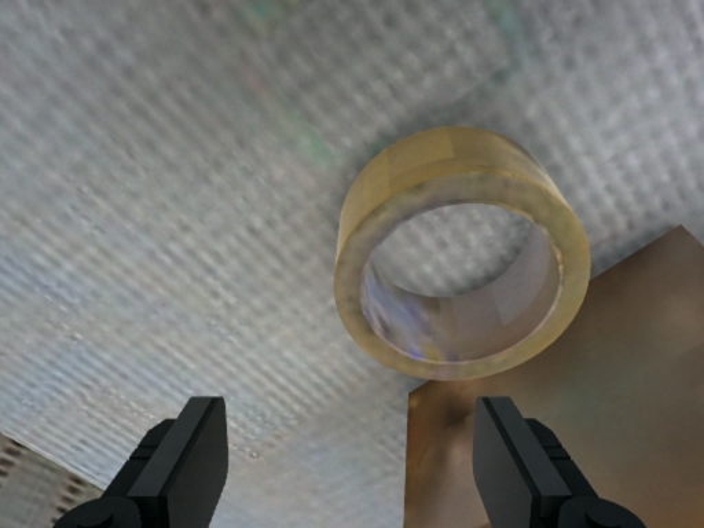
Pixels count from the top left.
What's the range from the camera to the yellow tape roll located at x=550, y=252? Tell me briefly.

About 208 millimetres from the camera.

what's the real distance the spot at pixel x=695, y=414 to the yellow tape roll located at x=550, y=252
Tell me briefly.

roughly 74 millimetres

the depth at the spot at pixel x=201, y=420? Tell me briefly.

108 millimetres.

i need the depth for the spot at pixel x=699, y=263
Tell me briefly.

About 218 millimetres from the camera.

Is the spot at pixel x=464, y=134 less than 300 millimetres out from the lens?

Yes

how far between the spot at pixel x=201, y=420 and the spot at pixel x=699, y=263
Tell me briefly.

About 210 millimetres apart.

